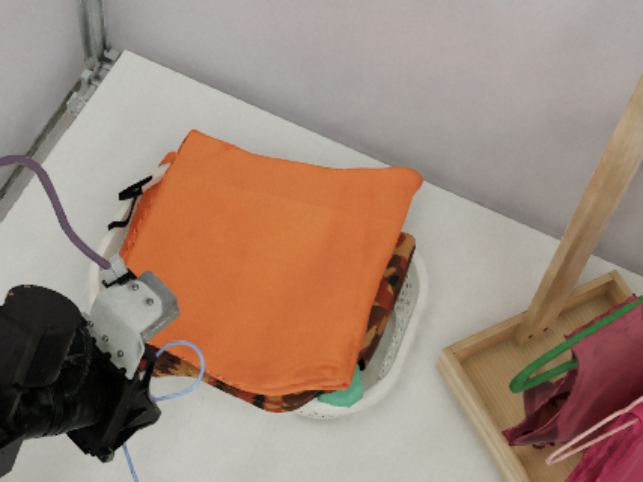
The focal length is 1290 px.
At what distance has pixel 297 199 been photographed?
140.4cm

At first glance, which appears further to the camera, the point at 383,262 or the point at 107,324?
the point at 383,262

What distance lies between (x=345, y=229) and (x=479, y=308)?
0.230 meters

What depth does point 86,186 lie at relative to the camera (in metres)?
1.563

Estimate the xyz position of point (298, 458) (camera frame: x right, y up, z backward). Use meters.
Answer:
(-0.025, -0.238, -1.410)

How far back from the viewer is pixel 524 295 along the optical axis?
1.534 metres

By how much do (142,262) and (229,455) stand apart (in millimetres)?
233

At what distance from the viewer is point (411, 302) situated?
1440mm

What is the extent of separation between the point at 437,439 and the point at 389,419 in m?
0.057

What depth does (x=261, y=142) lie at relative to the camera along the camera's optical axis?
5.299 feet

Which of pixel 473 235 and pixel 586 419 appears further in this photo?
pixel 473 235

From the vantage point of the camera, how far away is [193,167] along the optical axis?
4.698 ft

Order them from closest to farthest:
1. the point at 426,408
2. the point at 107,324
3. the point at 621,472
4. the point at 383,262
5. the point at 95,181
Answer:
the point at 107,324 → the point at 621,472 → the point at 383,262 → the point at 426,408 → the point at 95,181

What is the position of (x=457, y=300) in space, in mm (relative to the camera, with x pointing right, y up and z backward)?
(160, -70, -1524)

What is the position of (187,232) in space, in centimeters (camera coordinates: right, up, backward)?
(-14.5, 0.9, -139.1)

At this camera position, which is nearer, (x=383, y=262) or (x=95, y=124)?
(x=383, y=262)

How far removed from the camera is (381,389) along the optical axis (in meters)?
1.360

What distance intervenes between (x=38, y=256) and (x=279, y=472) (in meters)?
0.385

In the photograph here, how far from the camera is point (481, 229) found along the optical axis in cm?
157.6

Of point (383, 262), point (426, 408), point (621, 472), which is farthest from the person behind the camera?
point (426, 408)

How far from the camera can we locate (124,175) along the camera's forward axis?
157.5 centimetres

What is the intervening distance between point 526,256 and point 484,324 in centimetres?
11.0

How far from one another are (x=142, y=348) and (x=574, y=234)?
18.90 inches
